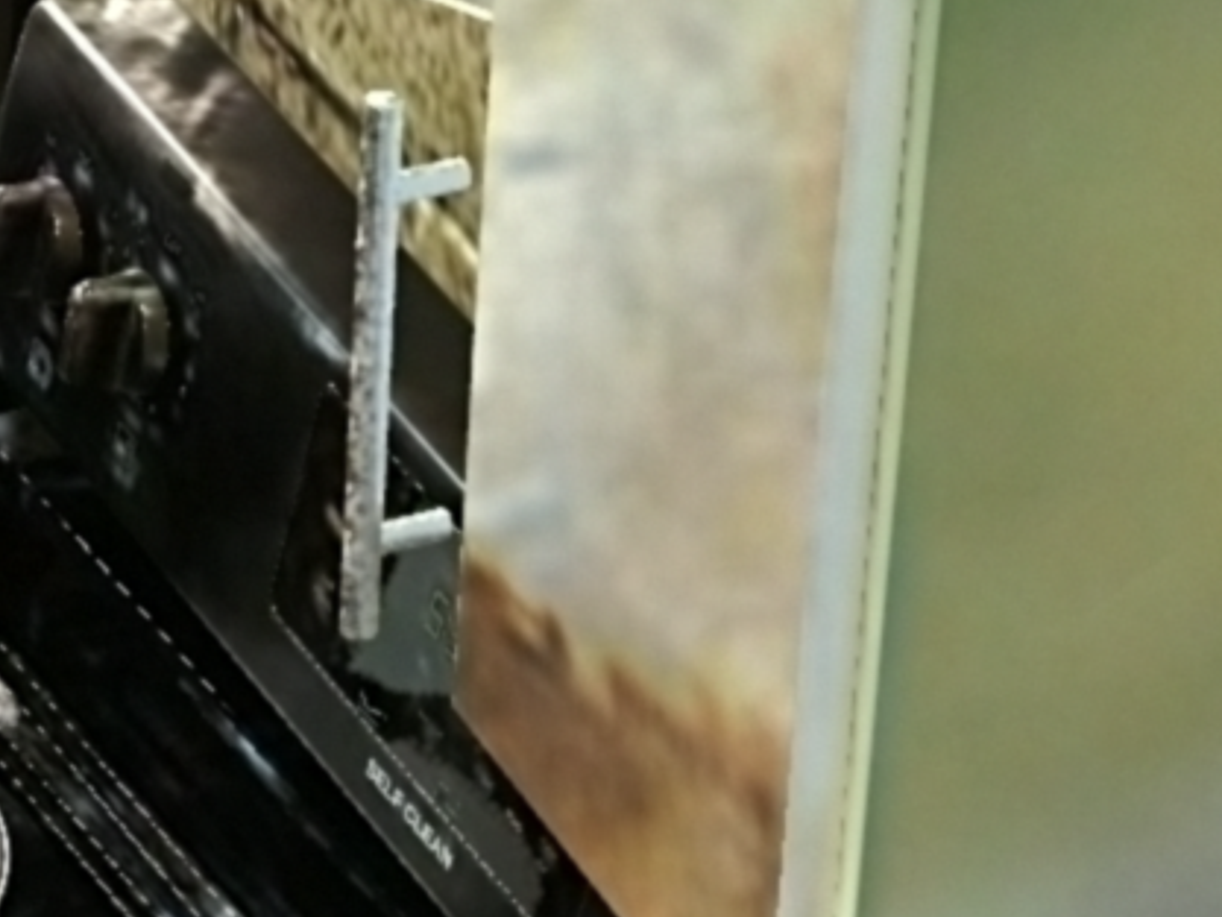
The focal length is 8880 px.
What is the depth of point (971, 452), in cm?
237.6
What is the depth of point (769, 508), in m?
2.40
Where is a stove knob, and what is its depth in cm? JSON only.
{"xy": [33, 247], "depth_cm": 338.1}
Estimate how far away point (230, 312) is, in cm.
329.2
